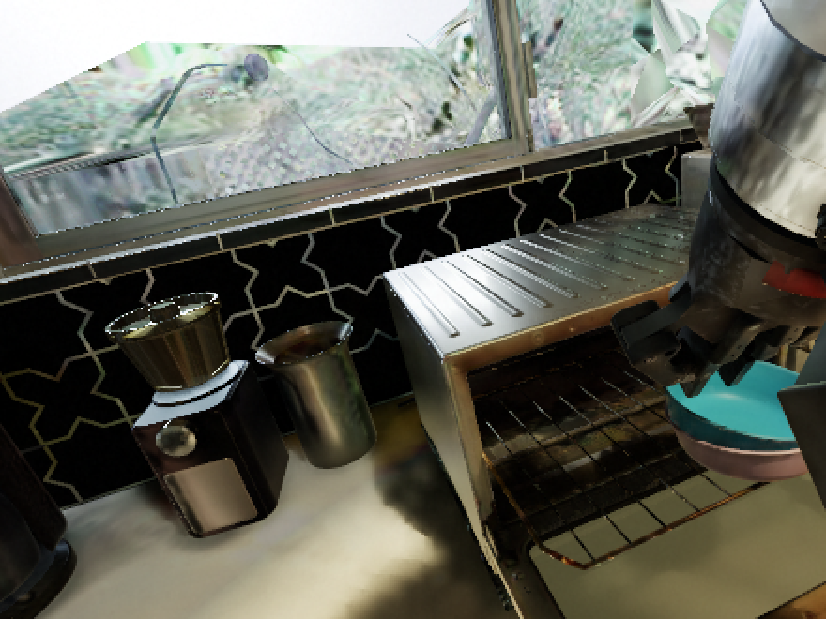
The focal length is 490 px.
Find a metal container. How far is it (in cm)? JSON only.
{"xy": [323, 383], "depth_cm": 64.6}
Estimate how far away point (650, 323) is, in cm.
22.5
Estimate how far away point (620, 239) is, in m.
0.58
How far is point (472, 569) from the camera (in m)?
0.50
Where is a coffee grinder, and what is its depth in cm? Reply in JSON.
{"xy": [194, 398], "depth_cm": 58.2}
